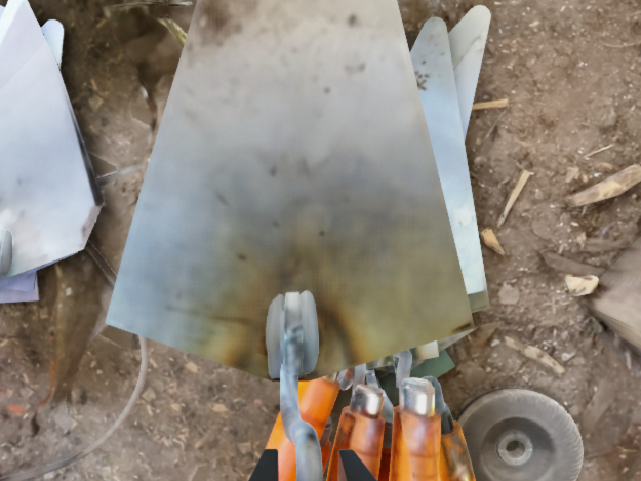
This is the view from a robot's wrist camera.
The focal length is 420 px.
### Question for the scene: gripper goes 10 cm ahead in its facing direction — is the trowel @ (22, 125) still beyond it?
yes

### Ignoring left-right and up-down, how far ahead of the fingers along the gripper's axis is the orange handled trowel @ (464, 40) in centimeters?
roughly 19 cm

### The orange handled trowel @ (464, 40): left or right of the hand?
right

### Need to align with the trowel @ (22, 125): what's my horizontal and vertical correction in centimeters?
left by 19 cm; up by 9 cm

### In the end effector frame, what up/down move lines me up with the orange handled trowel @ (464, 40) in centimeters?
up by 15 cm

